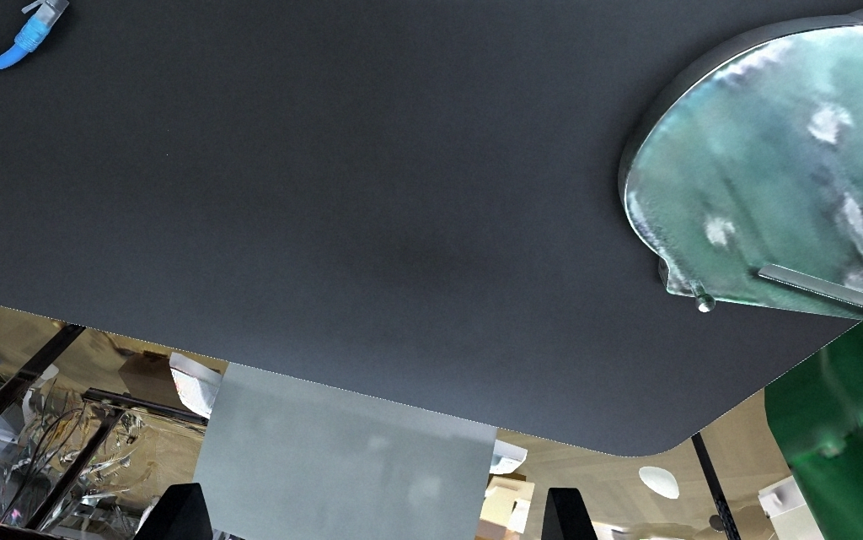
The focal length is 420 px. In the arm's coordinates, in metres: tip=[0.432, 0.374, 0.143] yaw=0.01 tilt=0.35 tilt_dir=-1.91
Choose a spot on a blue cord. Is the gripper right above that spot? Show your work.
Blue cord: pixel (36, 34)
Where the gripper would land: (446, 157)
Gap right in the image ≈ -0.228 m
Gap up in the image ≈ 0.066 m
Image right, in the arm's axes = (cos(yaw), sin(yaw)) = (cos(0.01), sin(0.01)) = (1.000, 0.010)
Image up, in the arm's axes = (-sin(yaw), cos(yaw)) = (-0.010, 1.000)
Move = gap right * image right + gap up * image up = -0.228 * (1.000, 0.010) + 0.066 * (-0.010, 1.000) = (-0.229, 0.064) m
Goal = tip + move = (0.432, 0.374) + (-0.229, 0.064) = (0.203, 0.438) m
Distance to move = sqrt((-0.229)^2 + 0.064^2) = 0.238 m
Lined up (within 0.02 m)? 0.238 >= 0.02, so no
